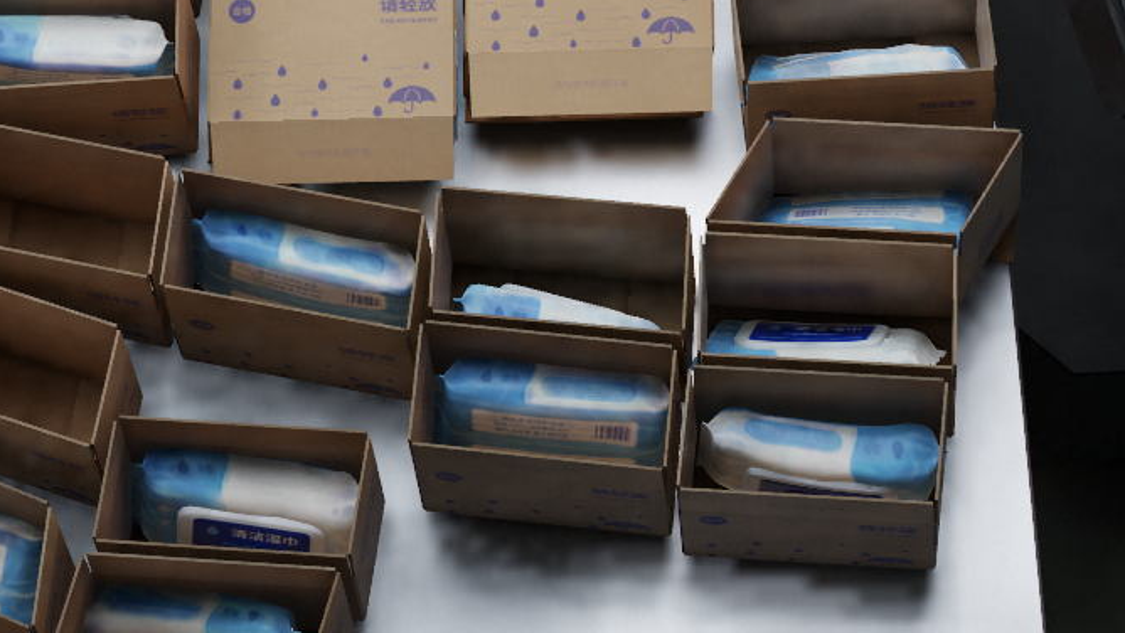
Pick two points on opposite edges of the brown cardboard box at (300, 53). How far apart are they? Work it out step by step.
True size: about 17.3 cm
Edges: (209, 53), (455, 53)
Apparent size = 455 - 209 = 246 px
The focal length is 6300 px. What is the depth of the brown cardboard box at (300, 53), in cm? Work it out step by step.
Distance = focal length * true size / apparent size = 6300 * 17.3 / 246 = 443.0 cm
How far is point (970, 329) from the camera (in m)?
4.381
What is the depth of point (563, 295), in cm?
441.2
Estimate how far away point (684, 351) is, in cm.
428.0
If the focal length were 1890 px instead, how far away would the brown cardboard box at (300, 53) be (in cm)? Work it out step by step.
Distance = focal length * true size / apparent size = 1890 * 17.3 / 246 = 132.9 cm
